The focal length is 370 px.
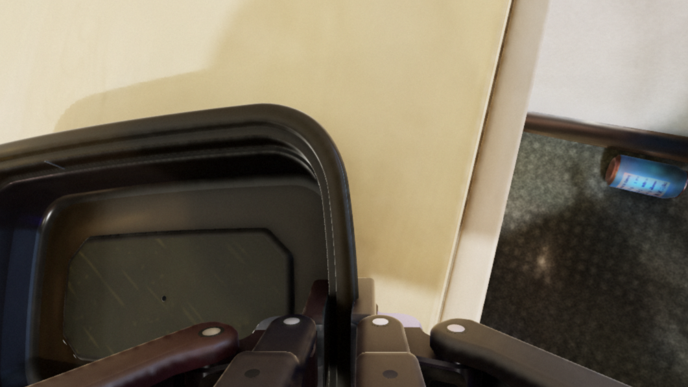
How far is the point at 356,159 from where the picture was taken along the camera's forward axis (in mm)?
184

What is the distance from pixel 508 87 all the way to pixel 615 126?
2.104ft

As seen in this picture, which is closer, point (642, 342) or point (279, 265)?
point (279, 265)

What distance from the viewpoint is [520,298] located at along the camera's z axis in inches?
30.82

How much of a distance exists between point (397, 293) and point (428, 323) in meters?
0.019

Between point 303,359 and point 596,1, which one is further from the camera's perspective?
point 596,1

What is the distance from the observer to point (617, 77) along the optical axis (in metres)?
0.532

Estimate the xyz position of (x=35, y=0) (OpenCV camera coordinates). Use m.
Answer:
(-0.231, -0.145, 0.297)

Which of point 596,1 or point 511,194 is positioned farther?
point 511,194

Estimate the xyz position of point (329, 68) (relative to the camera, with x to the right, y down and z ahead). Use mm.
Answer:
(-7, -65, 197)

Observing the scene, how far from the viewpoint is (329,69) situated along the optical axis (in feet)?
0.647

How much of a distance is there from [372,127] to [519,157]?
0.754 m

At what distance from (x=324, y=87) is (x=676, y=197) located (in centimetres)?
81.8

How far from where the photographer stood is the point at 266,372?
0.063m

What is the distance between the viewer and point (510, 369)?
69mm

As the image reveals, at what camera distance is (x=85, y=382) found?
0.069m

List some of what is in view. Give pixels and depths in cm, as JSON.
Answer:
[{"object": "blue can", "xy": [659, 175], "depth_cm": 67.5}]

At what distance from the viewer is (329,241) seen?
0.122m
